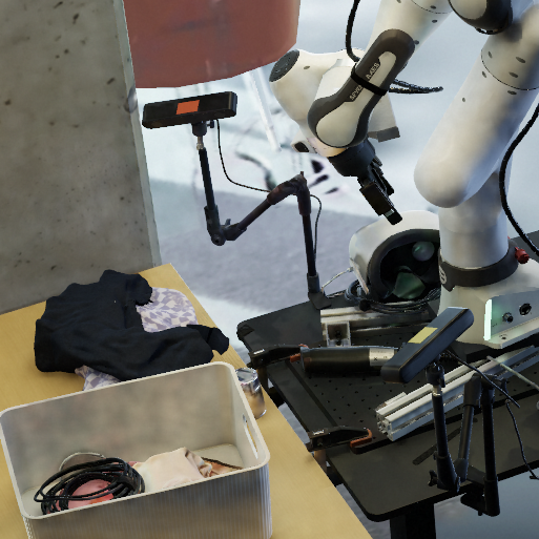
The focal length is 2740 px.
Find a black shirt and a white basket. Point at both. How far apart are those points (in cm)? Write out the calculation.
Black shirt: at (102, 316), depth ≈ 461.8 cm
White basket: at (184, 517), depth ≈ 415.7 cm
Gap in the image plane ≈ 34.9 cm
Depth gap = 461.8 − 415.7 = 46.1 cm
Distance = √(gap in the image plane² + depth gap²) = √(34.9² + 46.1²) = 57.8 cm
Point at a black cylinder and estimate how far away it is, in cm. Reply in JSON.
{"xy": [350, 357], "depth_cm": 455.3}
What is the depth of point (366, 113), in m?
4.358
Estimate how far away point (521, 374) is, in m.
4.537
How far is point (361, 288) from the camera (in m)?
4.754
